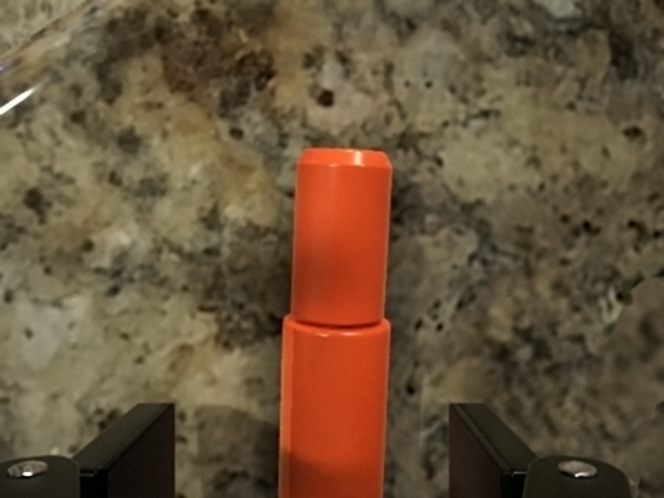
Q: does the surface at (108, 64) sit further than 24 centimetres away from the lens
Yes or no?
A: No
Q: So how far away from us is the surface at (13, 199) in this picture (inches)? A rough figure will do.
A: About 5 inches
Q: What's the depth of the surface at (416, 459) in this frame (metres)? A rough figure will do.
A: About 0.14 metres
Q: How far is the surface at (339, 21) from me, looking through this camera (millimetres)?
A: About 127 millimetres
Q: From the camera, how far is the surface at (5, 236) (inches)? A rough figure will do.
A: About 5 inches
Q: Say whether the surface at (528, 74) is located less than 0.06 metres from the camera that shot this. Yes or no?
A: No
